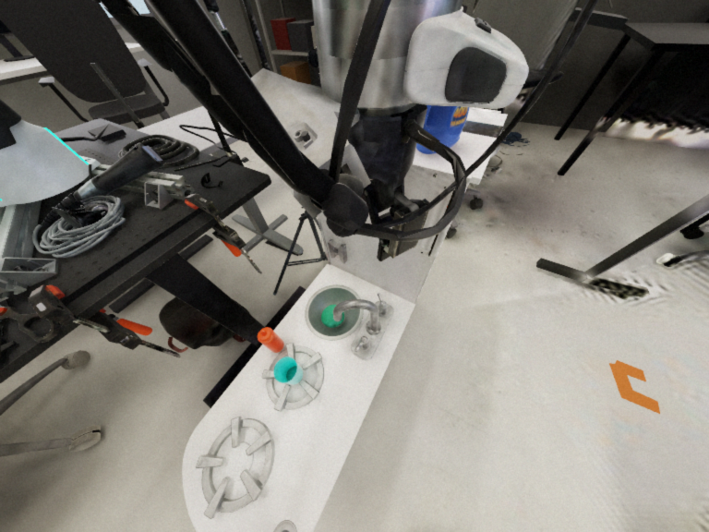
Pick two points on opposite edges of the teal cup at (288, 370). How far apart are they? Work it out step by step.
Real size ≈ 5.9 cm
Edges: (274, 370), (302, 370)
Apparent size = 302 − 274 = 28 px
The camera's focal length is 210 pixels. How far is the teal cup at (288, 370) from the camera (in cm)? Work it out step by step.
Distance = focal length × real size / apparent size = 210 × 5.9 / 28 = 44.2 cm
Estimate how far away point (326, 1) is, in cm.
10.4
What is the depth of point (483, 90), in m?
0.12
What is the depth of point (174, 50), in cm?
6.9
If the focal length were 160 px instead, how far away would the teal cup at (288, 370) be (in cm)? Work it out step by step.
Distance = focal length × real size / apparent size = 160 × 5.9 / 28 = 33.7 cm
